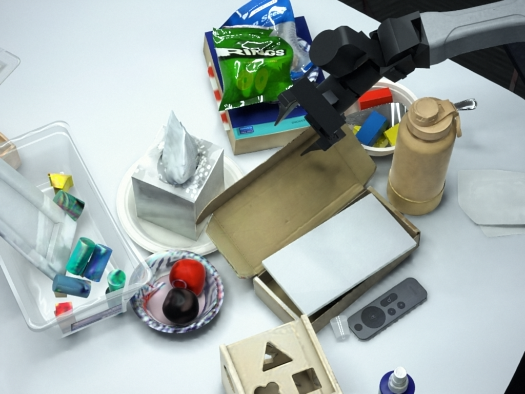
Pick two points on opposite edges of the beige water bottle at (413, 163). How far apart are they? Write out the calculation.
True span ≈ 9.0 cm
Endpoints: (392, 159), (447, 170)
Apparent span = sqrt((447 - 392)^2 + (170 - 159)^2) = 56 px
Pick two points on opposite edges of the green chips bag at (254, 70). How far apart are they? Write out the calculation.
True span ≈ 13.6 cm
Endpoints: (251, 25), (257, 103)
Apparent span = sqrt((257 - 251)^2 + (103 - 25)^2) = 78 px
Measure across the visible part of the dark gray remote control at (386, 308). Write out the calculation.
True span ≈ 4.8 cm
Endpoints: (378, 296), (395, 320)
Apparent span = sqrt((395 - 378)^2 + (320 - 296)^2) = 29 px
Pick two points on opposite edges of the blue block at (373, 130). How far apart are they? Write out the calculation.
True span ≈ 3.8 cm
Endpoints: (363, 123), (380, 135)
Apparent span = sqrt((380 - 363)^2 + (135 - 123)^2) = 21 px
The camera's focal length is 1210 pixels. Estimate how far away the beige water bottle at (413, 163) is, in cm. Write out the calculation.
Depth = focal length * true span / apparent span = 1210 * 9.0 / 56 = 194.5 cm
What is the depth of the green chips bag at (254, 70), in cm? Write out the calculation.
Depth = focal length * true span / apparent span = 1210 * 13.6 / 78 = 211.0 cm
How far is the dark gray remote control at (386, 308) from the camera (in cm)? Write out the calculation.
Depth = focal length * true span / apparent span = 1210 * 4.8 / 29 = 200.3 cm
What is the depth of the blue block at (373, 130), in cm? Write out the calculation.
Depth = focal length * true span / apparent span = 1210 * 3.8 / 21 = 219.0 cm
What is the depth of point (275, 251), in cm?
196.1
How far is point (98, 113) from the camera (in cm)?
215.8
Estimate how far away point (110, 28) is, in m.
2.257
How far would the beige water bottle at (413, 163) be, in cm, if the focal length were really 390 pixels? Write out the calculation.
Depth = focal length * true span / apparent span = 390 * 9.0 / 56 = 62.7 cm
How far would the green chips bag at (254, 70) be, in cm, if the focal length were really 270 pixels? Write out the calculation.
Depth = focal length * true span / apparent span = 270 * 13.6 / 78 = 47.1 cm
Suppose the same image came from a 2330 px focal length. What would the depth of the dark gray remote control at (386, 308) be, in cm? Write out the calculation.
Depth = focal length * true span / apparent span = 2330 * 4.8 / 29 = 385.7 cm
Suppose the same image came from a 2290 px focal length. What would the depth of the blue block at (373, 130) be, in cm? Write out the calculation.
Depth = focal length * true span / apparent span = 2290 * 3.8 / 21 = 414.4 cm
